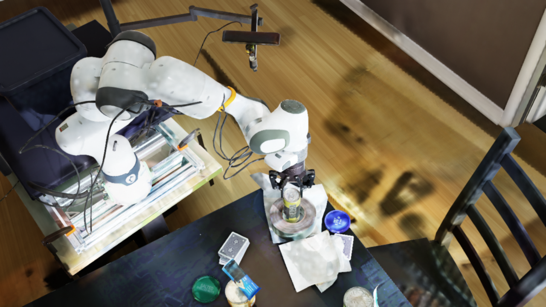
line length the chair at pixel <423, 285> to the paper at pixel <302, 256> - 1.7 ft
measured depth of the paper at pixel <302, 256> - 5.2 ft
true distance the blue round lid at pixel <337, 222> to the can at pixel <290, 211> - 0.6 ft
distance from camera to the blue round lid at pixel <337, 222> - 5.4 ft
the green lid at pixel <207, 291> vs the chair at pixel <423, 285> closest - The green lid
